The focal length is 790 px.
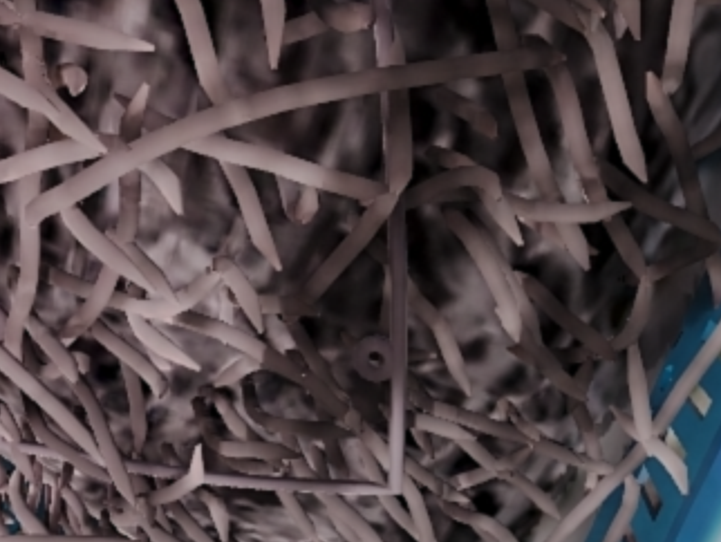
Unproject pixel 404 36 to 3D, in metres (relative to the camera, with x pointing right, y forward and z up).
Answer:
(0.005, 0.095, 0.026)

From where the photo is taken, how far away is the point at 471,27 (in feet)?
0.314

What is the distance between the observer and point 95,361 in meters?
0.120

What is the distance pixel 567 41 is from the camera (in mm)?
98

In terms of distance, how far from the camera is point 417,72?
7.8 cm

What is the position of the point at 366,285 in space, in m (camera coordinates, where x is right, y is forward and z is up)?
(0.001, 0.107, -0.003)

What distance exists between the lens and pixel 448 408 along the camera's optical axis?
10.1cm

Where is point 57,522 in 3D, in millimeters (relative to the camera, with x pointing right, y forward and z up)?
(-62, 155, -52)

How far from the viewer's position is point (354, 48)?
0.095 meters

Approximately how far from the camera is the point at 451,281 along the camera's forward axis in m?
0.107

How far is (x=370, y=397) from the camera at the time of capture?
117 millimetres

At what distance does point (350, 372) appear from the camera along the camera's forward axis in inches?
4.52
